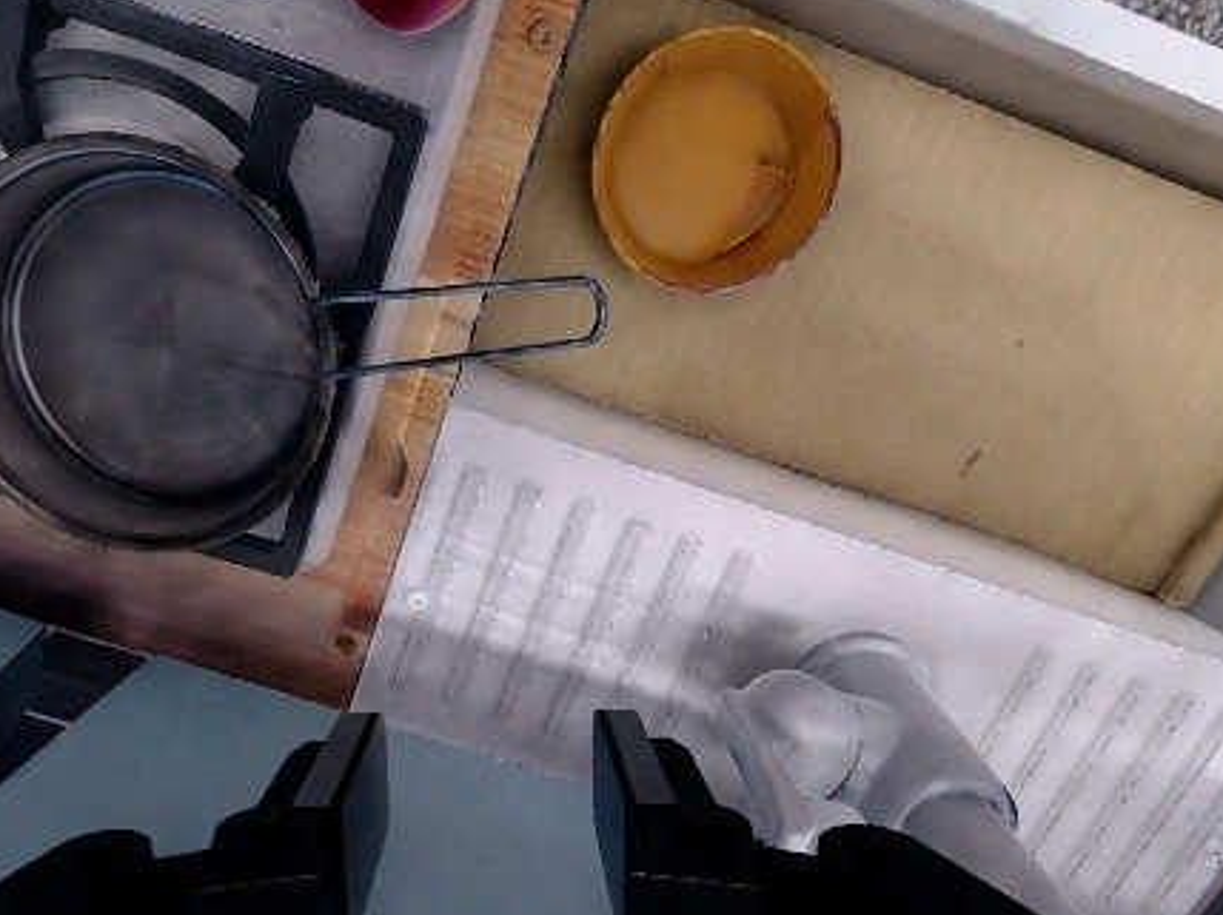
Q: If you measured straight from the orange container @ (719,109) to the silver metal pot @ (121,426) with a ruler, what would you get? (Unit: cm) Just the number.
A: 23.5
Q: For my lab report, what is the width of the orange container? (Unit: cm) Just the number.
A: 8.2
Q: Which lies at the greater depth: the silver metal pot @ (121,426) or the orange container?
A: orange container
